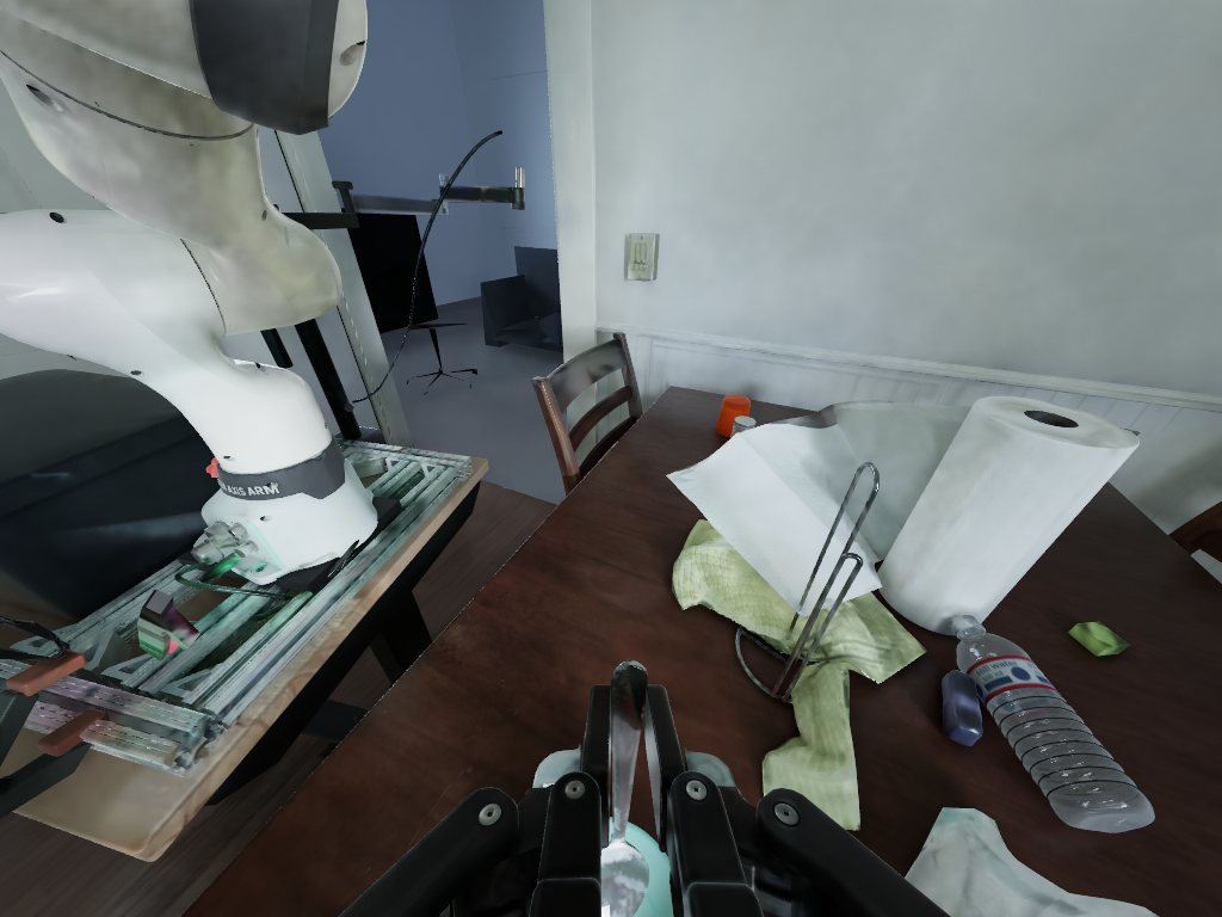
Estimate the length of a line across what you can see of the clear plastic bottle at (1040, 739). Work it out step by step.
True size: about 6.8 cm
Edges: (1018, 758), (1075, 711)
Size in pixels = sqrt((1075 - 1018)^2 + (758 - 711)^2) = 74 px
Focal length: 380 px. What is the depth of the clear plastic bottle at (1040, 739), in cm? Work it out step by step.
Distance = focal length * true size / size in pixels = 380 * 6.8 / 74 = 34.9 cm
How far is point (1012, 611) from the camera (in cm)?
52.0
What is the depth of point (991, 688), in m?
0.396
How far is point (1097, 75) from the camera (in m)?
0.625
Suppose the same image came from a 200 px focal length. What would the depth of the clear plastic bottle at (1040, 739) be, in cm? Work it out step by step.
Distance = focal length * true size / size in pixels = 200 * 6.8 / 74 = 18.4 cm
